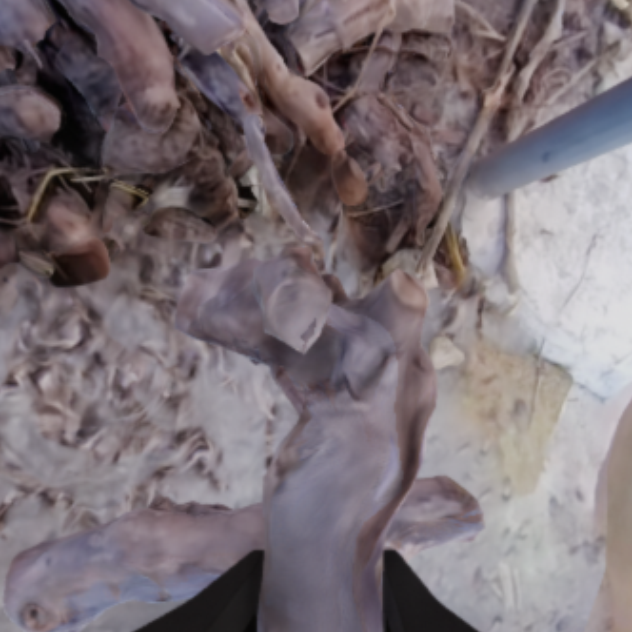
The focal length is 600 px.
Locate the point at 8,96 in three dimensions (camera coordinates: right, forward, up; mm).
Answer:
(-226, 483, 160)

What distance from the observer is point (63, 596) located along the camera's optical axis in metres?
0.277

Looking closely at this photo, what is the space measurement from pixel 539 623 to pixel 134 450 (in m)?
0.570

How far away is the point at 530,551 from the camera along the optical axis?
736 millimetres

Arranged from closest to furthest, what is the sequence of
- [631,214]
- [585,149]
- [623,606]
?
[585,149] < [631,214] < [623,606]

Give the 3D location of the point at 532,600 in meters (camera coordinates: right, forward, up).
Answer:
(0.286, 0.735, -0.377)

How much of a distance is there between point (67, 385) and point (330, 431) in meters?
0.517

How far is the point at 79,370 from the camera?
0.587 metres

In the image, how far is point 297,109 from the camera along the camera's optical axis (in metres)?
0.555

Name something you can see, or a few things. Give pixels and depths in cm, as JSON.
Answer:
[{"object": "root", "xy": [398, 157], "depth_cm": 62.4}, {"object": "short thick plant debris", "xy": [366, 6], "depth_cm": 56.8}, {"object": "grey pipe", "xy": [625, 115], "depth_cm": 44.1}]

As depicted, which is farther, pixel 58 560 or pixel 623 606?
pixel 623 606

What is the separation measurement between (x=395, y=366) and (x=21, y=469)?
1.761ft

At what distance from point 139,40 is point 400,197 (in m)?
0.303

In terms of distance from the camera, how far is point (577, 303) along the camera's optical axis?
2.408 feet

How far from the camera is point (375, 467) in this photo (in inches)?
4.89

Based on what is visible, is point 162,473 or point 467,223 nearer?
point 162,473

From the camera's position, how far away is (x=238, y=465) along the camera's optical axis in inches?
24.76

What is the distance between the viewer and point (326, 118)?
1.853 ft
